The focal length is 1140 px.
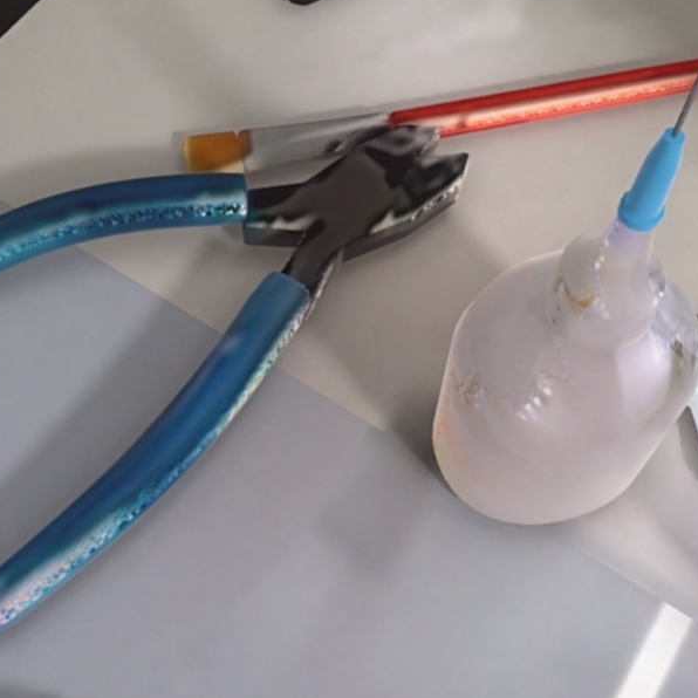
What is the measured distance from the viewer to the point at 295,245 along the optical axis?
0.782ft

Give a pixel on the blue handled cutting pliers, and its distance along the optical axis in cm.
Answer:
(378, 209), 23.6 cm

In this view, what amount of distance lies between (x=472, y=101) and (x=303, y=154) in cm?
4.0

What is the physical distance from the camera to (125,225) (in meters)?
0.230

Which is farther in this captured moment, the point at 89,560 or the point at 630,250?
the point at 89,560

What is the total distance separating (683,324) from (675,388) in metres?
0.010

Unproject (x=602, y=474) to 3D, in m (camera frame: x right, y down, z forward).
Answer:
(0.043, 0.021, 0.195)

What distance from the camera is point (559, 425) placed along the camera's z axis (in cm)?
17.7

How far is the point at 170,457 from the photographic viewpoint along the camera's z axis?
8.12 inches

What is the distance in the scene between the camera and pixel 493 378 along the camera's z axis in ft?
0.589

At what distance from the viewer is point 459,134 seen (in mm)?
255

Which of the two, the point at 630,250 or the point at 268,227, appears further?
the point at 268,227

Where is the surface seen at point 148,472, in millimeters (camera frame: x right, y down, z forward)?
(-36, 22, 205)

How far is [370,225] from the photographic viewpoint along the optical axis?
9.20 inches

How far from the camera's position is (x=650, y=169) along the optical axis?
0.141 m

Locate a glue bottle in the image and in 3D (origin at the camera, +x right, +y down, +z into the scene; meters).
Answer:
[568, 392], at (0.033, 0.007, 0.175)

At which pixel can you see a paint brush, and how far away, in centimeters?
[282, 150], 24.8 centimeters

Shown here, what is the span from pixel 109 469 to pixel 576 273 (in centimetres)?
9.3

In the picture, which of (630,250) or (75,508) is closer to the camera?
(630,250)

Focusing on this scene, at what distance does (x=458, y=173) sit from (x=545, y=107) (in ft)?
0.102
